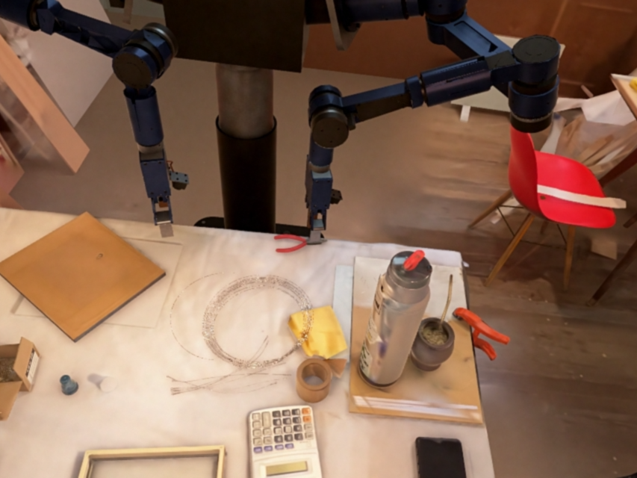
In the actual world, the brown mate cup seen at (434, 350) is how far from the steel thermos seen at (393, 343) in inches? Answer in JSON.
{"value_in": 5.0}
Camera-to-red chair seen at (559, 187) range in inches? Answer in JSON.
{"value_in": 85.9}
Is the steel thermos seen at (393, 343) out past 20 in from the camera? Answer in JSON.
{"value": true}
